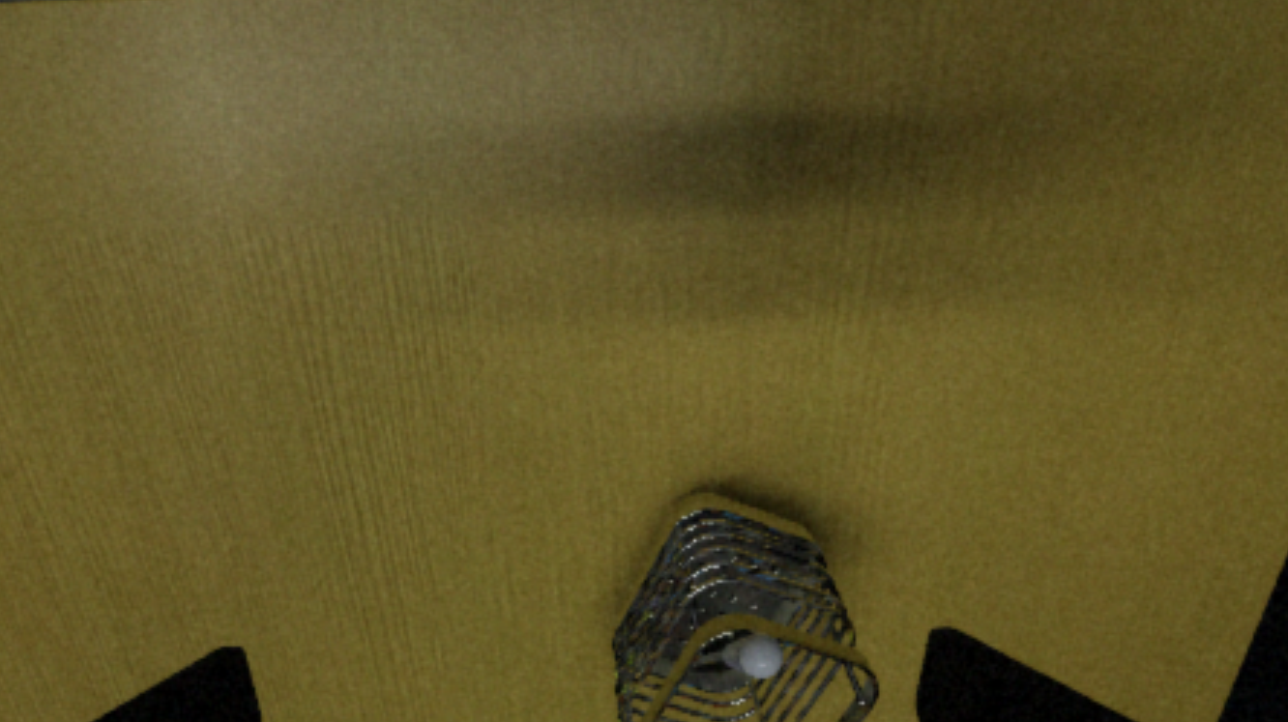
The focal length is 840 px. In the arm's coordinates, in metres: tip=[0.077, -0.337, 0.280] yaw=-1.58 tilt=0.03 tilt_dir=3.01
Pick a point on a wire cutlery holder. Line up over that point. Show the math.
Wire cutlery holder: at (712, 604)
Going straight down, the gripper lands at: (580, 221)
Gap right in the image ≈ 0.061 m
Gap up in the image ≈ -0.185 m
Image right, in the arm's axes = (cos(yaw), sin(yaw)) = (cos(-1.58), sin(-1.58)) = (-0.009, -1.000)
Image up, in the arm's axes = (-sin(yaw), cos(yaw)) = (1.000, -0.009)
Move = gap right · image right + gap up · image up = 0.061 · (-0.009, -1.000) + (-0.185) · (1.000, -0.009) = (-0.186, -0.059) m
Target = tip + move = (0.077, -0.337) + (-0.186, -0.059) = (-0.109, -0.396) m
Distance to move = √((-0.186)² + (-0.059)²) = 0.195 m
Lined up to begin with (within 0.02 m)? 0.195 ≥ 0.02, so no
